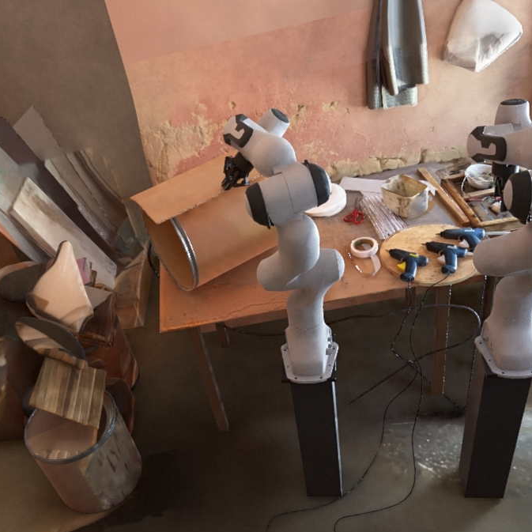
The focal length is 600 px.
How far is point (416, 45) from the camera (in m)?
2.347
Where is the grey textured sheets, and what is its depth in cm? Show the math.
Pixel: (395, 84)
Edge pixels: (366, 54), (427, 54)
Span in the image = 427 − 366 = 61 px
Actual span ≈ 23.5 cm
Distance = focal length × actual span / span in the image = 600 × 23.5 / 61 = 231.1 cm
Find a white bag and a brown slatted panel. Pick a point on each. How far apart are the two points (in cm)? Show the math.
White bag: at (483, 20), depth ≈ 229.4 cm
Brown slatted panel: at (84, 401), depth ≈ 241.0 cm
Gap across the image ≈ 213.5 cm
Depth gap = 241.0 − 229.4 = 11.6 cm
Total distance = √(gap across the image² + depth gap²) = √(213.5² + 11.6²) = 213.8 cm
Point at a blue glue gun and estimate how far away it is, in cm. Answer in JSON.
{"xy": [448, 251], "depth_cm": 217.9}
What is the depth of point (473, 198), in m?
2.441
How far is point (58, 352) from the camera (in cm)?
249.3
